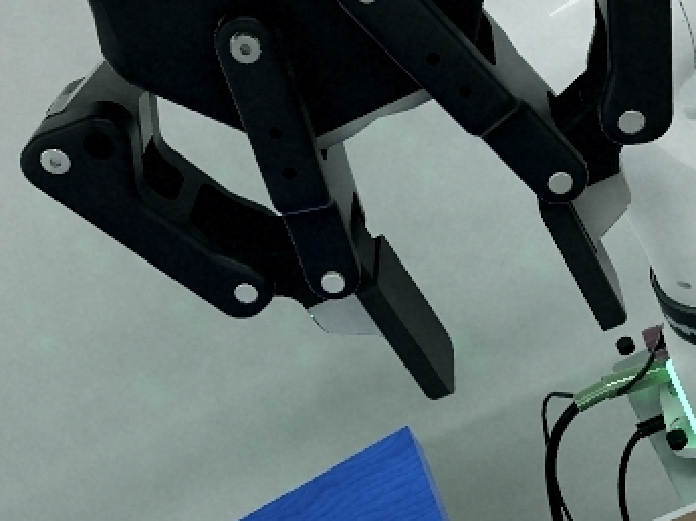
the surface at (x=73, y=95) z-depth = 0.223 m
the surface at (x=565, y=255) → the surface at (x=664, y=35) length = 0.054 m
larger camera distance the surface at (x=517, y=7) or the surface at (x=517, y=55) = the surface at (x=517, y=7)
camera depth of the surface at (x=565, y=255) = 0.229 m
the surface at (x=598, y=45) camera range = 0.222 m
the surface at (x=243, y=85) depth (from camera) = 0.204 m
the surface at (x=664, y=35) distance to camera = 0.196 m
